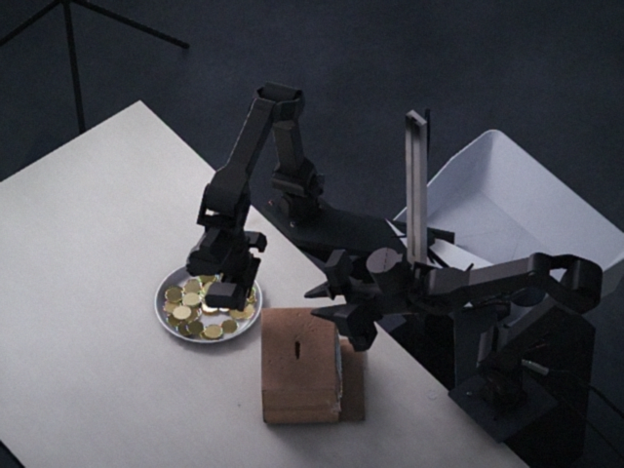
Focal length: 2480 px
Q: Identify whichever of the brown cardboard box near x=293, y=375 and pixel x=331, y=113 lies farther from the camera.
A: Pixel x=331, y=113
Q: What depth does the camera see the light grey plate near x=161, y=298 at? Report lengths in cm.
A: 467 centimetres
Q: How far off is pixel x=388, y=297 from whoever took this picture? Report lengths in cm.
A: 428 centimetres
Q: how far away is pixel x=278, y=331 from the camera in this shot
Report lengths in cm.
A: 449 centimetres
